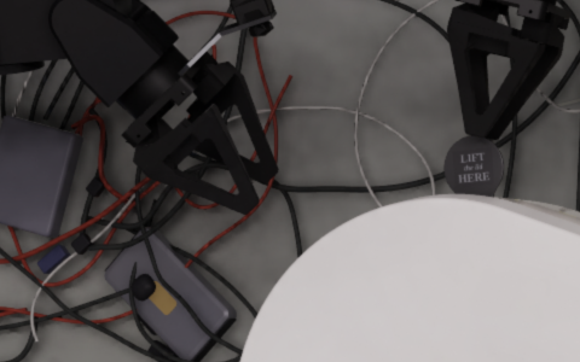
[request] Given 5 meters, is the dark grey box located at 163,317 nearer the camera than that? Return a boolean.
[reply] true
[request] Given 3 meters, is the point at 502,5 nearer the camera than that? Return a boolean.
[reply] true
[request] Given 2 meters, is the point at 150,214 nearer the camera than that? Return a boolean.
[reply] false
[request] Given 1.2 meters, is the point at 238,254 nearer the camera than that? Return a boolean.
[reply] false
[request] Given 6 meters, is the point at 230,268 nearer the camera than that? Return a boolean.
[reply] true
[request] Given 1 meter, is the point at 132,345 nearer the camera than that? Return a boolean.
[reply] false
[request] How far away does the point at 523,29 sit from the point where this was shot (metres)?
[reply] 2.20
